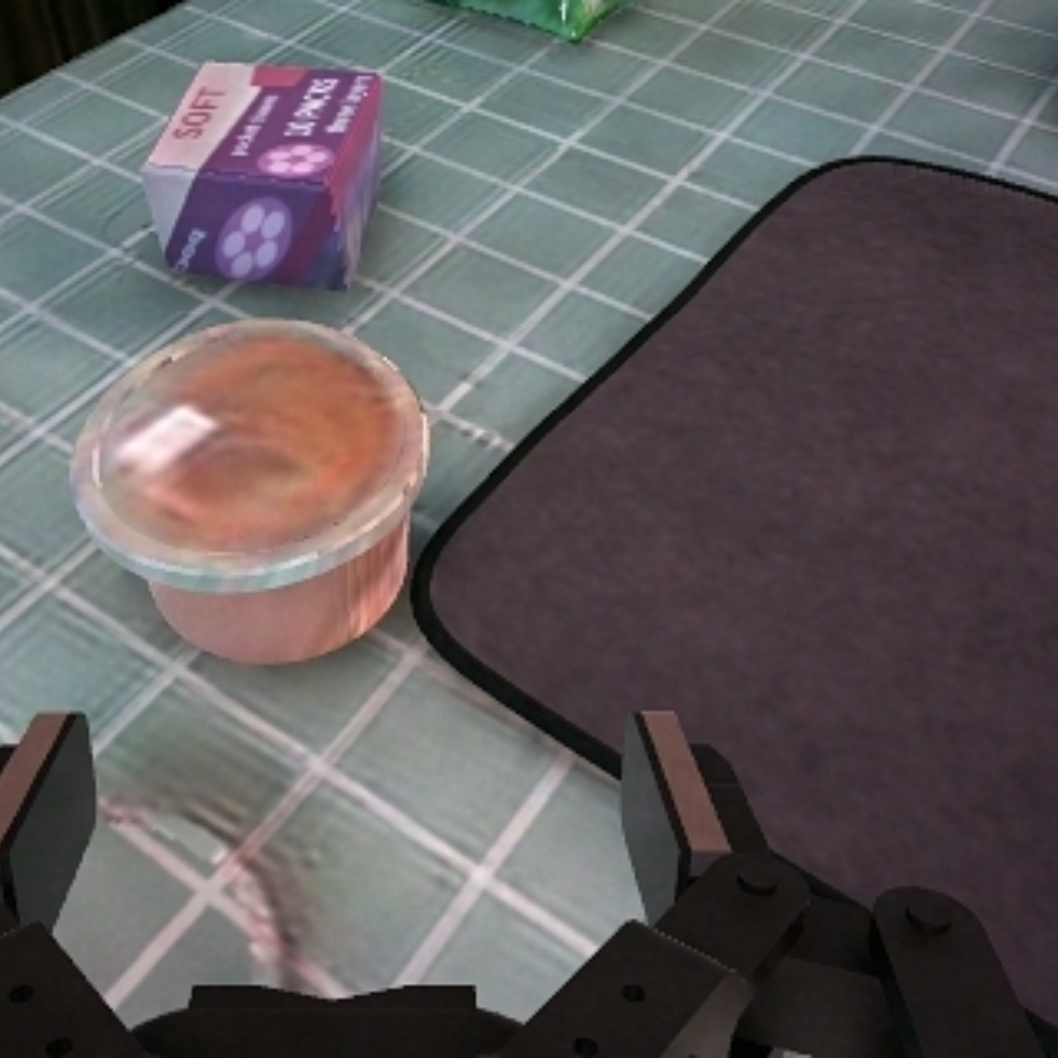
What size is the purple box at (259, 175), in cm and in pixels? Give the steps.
Physical size ≈ 7.9 cm
Endpoints: (253, 280), (266, 66)
Apparent size = √((266 − 253)² + (280 − 66)²) = 214 px
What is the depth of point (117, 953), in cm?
25.0
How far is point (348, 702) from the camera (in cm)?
29.0
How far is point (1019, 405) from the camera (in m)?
0.35
